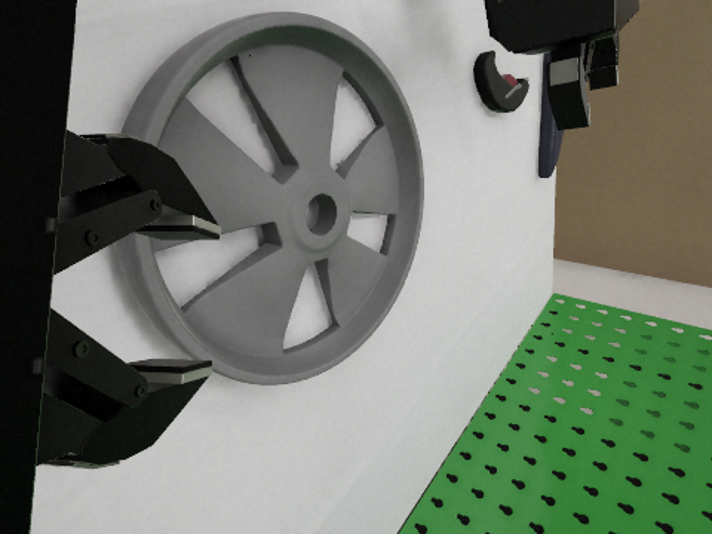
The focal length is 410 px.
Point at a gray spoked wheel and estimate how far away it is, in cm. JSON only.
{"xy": [358, 287], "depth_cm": 42.0}
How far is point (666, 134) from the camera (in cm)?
134.5
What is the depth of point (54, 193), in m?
0.067
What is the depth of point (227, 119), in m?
0.297
